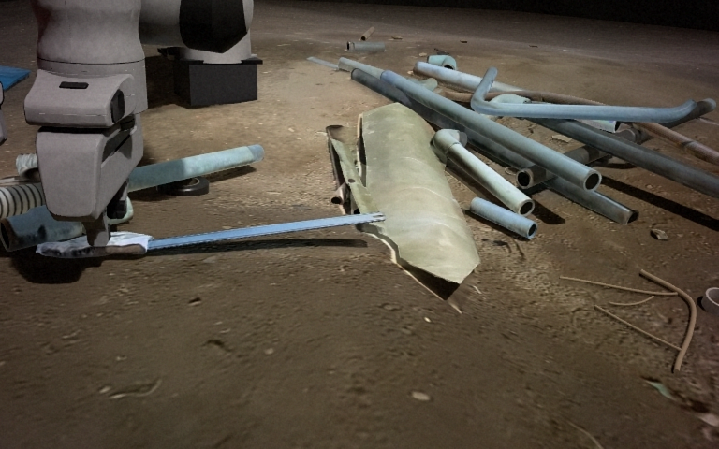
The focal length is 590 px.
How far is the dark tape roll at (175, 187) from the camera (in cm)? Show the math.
Real span: about 6.6 cm
Edge pixels: (158, 190), (208, 184)
Apparent span = sqrt((208 - 158)^2 + (190 - 184)^2) = 50 px
Distance = focal length * real span / apparent span = 590 * 6.6 / 50 = 77.9 cm
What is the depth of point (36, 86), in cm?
47.5
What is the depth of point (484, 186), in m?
0.91
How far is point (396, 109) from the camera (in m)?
1.14
